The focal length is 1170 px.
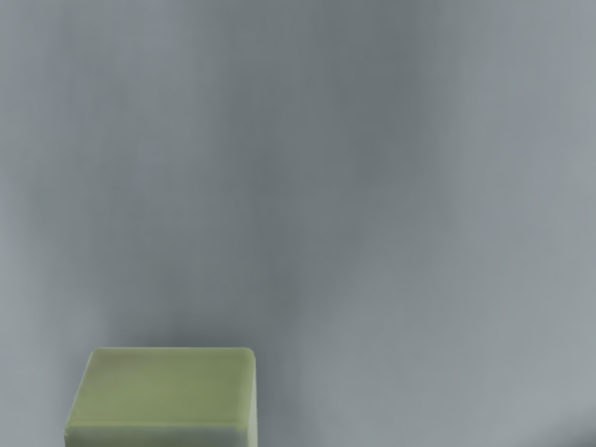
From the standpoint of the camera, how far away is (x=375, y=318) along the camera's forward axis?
185mm

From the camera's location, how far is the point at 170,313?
0.185m

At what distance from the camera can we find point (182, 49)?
0.557ft

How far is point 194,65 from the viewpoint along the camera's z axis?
0.559 ft

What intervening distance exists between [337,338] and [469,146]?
1.47 inches

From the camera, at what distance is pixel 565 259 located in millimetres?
180

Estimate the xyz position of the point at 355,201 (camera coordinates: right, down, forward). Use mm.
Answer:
(9, -3, 177)

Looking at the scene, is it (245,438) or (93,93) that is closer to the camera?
(245,438)

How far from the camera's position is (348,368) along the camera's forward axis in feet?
0.617

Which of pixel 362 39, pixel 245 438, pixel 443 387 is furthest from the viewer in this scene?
pixel 443 387

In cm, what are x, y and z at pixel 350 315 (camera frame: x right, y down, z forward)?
(0.8, 1.5, 18.4)

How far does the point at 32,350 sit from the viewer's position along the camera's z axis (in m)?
0.188

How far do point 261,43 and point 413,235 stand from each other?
37 mm

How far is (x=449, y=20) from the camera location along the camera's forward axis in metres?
0.167

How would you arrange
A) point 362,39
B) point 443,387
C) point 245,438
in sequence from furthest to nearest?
point 443,387
point 362,39
point 245,438

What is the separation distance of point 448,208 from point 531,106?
0.78 inches

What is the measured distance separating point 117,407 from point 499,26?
0.077m

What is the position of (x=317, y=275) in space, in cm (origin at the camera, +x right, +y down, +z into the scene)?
(0.3, 0.8, 18.2)

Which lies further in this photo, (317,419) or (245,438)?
(317,419)

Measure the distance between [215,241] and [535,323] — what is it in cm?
5.2

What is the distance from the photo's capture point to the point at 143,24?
0.553ft

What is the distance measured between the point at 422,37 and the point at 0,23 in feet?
0.198
